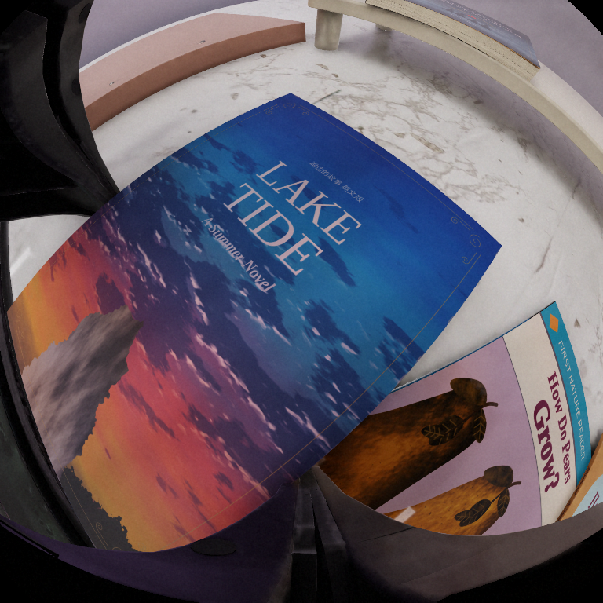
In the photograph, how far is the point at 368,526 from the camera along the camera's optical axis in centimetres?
3.6

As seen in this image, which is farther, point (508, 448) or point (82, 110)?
point (508, 448)

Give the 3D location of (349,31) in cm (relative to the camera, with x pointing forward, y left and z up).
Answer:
(23.1, -6.2, 34.7)

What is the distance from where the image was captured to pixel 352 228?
102mm

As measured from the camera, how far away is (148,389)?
0.263ft

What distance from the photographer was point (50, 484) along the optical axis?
9.2cm

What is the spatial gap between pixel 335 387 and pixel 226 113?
0.626 ft

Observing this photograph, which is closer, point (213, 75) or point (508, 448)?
point (508, 448)

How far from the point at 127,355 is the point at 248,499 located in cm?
6.4

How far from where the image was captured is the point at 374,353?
84 millimetres

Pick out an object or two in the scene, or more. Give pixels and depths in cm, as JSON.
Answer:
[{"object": "pinkish rectangular slab", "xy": [187, 41], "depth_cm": 18.2}]

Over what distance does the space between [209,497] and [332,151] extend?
14.7 cm

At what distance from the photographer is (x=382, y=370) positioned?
82 millimetres

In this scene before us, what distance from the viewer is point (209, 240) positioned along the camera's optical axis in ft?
0.330

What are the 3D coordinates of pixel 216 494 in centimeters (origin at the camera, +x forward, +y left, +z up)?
(6.6, 2.5, -5.8)

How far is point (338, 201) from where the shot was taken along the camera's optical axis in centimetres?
10.7

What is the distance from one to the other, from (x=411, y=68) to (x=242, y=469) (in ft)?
1.137

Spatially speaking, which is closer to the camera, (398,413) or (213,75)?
(398,413)
